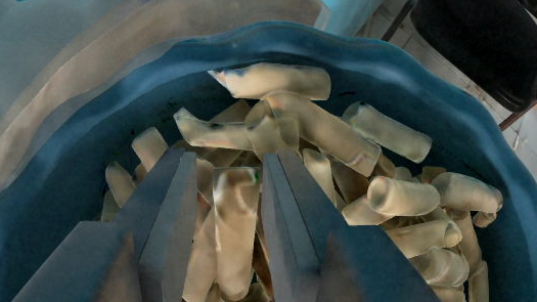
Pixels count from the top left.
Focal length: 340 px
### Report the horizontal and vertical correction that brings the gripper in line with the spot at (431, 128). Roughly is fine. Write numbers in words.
right by three inches, up by zero inches

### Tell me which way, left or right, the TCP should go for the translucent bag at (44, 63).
left

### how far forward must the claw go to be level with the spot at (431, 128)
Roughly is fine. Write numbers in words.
two inches

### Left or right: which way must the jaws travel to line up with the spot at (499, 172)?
right

